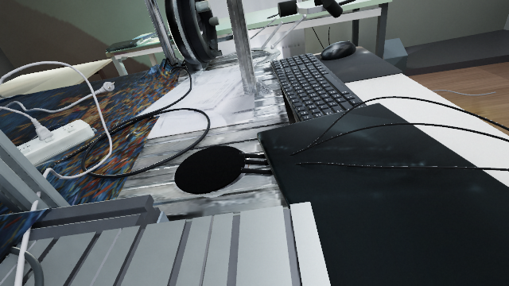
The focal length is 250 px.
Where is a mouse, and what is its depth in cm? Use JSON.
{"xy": [340, 49], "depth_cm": 70.8}
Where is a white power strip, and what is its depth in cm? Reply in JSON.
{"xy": [63, 141], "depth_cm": 51.1}
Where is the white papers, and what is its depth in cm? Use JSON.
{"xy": [222, 111], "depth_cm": 53.1}
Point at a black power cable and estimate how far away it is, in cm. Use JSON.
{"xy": [184, 151], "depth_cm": 42.3}
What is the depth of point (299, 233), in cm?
17.4
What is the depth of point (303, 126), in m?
0.392
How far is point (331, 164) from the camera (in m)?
0.305
